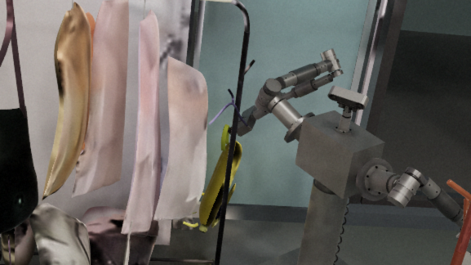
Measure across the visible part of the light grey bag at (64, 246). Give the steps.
True size ~ 23.3 cm
Opposite edges: (38, 253), (89, 240)
Size in pixels = sqrt((89 - 38)**2 + (253 - 240)**2) = 53 px
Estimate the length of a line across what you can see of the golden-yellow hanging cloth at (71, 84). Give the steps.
True size ~ 73.0 cm
Opposite edges: (63, 184), (78, 4)
Size in pixels = sqrt((78 - 63)**2 + (184 - 4)**2) = 181 px
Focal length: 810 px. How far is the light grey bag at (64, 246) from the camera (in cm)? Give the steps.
Depth = focal length * true size / size in pixels = 810 * 23.3 / 53 = 356.1 cm
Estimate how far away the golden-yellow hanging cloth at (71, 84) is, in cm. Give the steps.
Depth = focal length * true size / size in pixels = 810 * 73.0 / 181 = 326.7 cm
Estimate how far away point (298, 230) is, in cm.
450.6
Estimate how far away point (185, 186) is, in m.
3.444
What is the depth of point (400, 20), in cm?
405.9
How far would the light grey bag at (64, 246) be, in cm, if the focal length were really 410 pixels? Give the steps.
Depth = focal length * true size / size in pixels = 410 * 23.3 / 53 = 180.2 cm
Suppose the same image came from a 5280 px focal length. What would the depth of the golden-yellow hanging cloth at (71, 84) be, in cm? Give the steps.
Depth = focal length * true size / size in pixels = 5280 * 73.0 / 181 = 2129.5 cm
